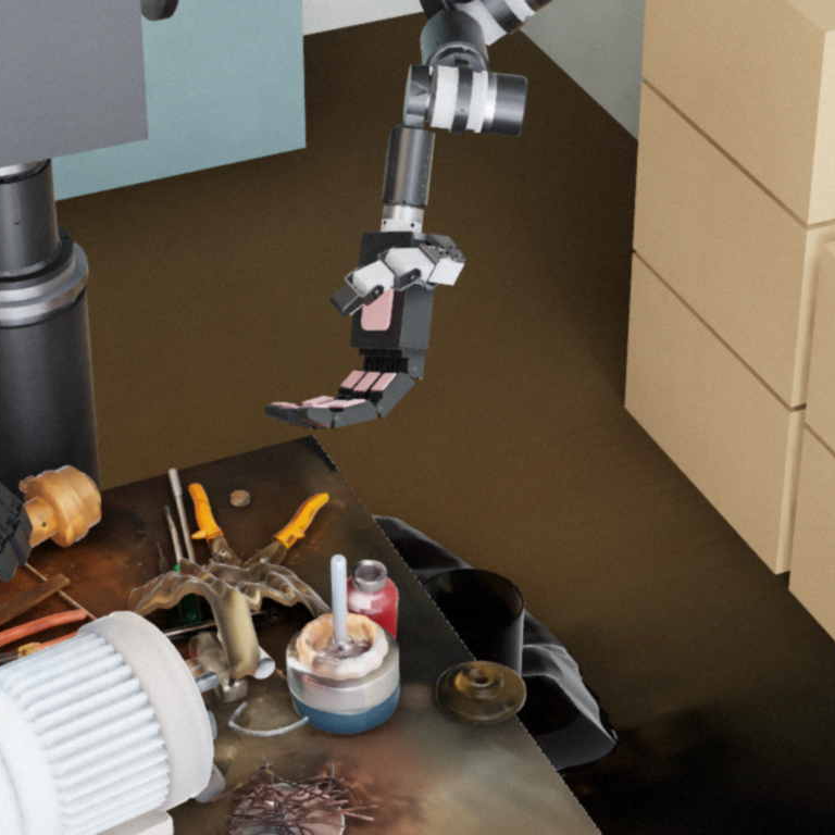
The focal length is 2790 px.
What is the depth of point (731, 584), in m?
4.25
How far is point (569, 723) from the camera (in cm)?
383.7
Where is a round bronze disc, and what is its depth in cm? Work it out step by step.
Position in the image: (496, 693)
Edges: (435, 692), (526, 692)
Size in the image = 526 - 435 = 91 px
True size ≈ 9.3 cm
Distance = focal length × true size / size in the image = 2790 × 9.3 / 91 = 285.1 cm
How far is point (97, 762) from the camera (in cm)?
260.7
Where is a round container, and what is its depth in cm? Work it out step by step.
Position in the image: (347, 695)
Edges: (287, 646), (396, 641)
Size in the image = √((396 - 287)² + (646 - 641)²) = 109 px
True size ≈ 11.2 cm
Distance = focal length × true size / size in the image = 2790 × 11.2 / 109 = 286.7 cm
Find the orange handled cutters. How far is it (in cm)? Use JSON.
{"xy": [276, 557], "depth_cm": 307.4}
